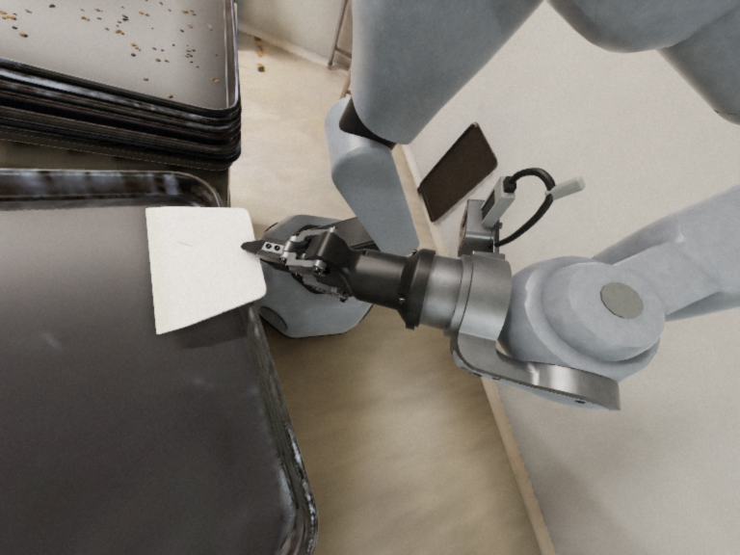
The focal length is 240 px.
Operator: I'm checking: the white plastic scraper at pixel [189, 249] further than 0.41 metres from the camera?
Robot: no
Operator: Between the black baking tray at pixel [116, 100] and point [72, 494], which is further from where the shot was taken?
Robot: The black baking tray at pixel [116, 100] is farther.
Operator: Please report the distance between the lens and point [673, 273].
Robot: Depth: 0.150 metres.
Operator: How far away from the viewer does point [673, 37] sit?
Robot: Point [673, 37] sits about 0.177 metres away.
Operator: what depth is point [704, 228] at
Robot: Around 0.156 metres.
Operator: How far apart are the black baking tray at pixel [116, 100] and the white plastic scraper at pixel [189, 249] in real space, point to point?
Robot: Straight line: 0.191 metres.
